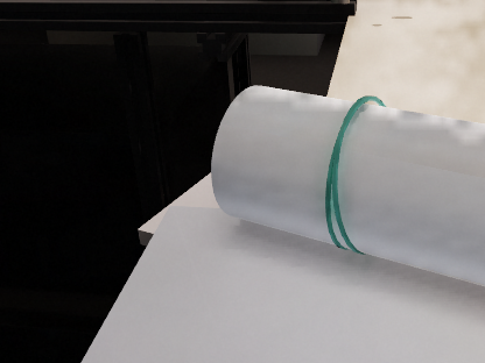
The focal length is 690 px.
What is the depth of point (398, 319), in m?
0.28
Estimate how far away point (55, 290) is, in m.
1.11
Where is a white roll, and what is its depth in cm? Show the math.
Pixel: (441, 171)
Edges: (386, 259), (425, 114)
Apparent span = √((425 − 386)² + (259 − 114)²) = 150 px
True span ≈ 6.3 cm
Depth = focal length × true span ÷ apparent span = 690 × 6.3 ÷ 150 = 29.0 cm
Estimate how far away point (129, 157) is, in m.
0.97
